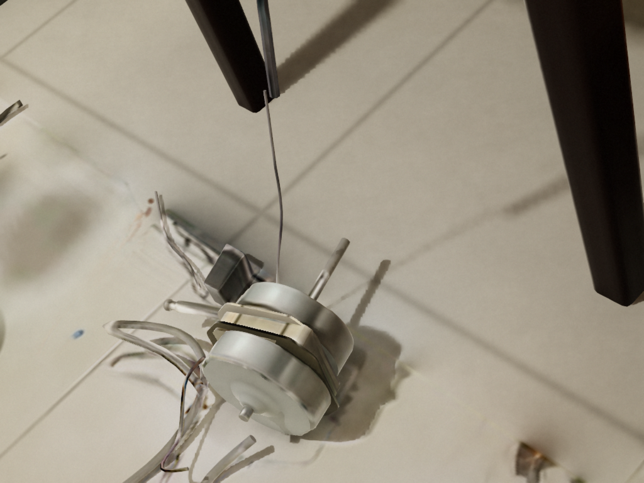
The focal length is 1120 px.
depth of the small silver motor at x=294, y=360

~75.7 centimetres.

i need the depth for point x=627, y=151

~69.8 centimetres.

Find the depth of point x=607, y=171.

~69.2 centimetres.

